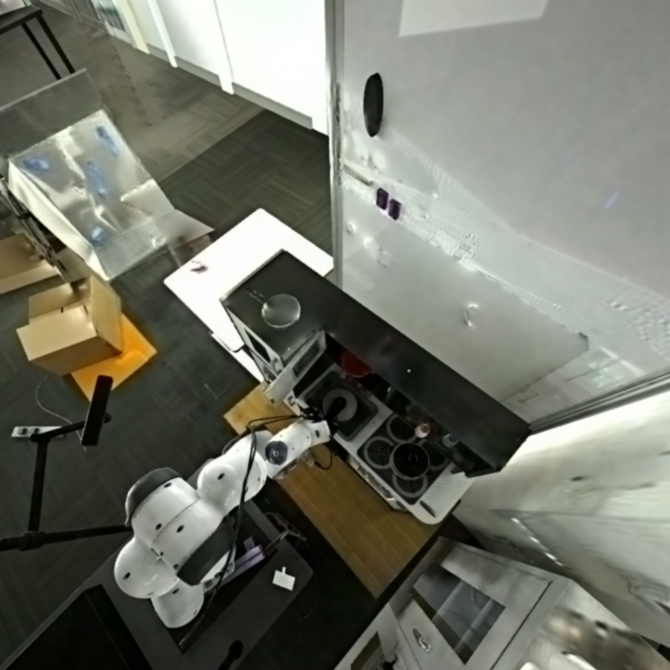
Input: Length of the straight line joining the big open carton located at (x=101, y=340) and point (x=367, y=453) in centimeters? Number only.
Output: 213.2
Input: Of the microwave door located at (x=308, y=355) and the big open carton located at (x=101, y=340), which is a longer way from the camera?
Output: big open carton
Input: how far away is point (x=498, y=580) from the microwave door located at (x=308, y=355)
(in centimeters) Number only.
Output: 95.1
